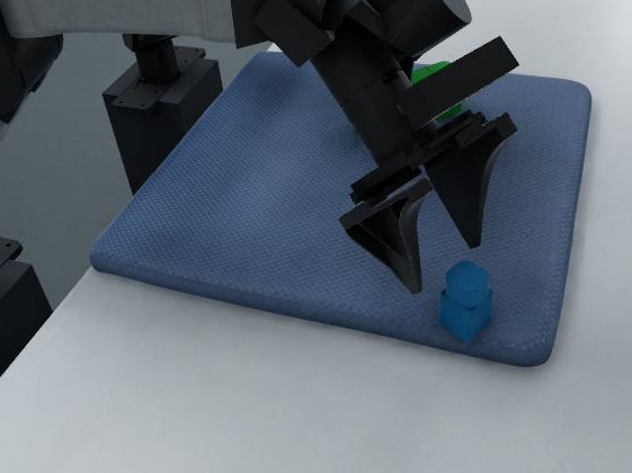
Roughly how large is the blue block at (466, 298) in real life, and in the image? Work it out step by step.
Actual size ≈ 6.7 cm
Edges: (463, 339), (469, 261)
Size in pixels = √((469 − 463)² + (339 − 261)²) = 78 px
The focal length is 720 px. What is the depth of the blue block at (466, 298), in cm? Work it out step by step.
Depth = focal length × actual size / size in pixels = 720 × 6.7 / 78 = 61.8 cm
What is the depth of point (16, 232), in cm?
196.4
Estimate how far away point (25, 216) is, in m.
2.015
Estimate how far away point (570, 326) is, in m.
0.634
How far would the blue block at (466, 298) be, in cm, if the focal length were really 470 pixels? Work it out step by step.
Depth = focal length × actual size / size in pixels = 470 × 6.7 / 78 = 40.4 cm
